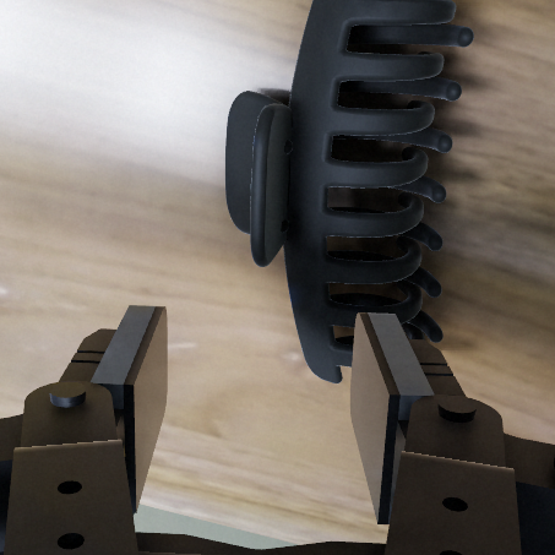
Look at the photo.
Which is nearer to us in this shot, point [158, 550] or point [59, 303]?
point [158, 550]
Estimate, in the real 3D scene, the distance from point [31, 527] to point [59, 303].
about 6.7in
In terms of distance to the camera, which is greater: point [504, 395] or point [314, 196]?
point [504, 395]
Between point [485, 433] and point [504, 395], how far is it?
about 5.9in
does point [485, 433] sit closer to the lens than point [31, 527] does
no
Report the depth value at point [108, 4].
about 8.4in
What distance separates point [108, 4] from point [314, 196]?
about 3.0in
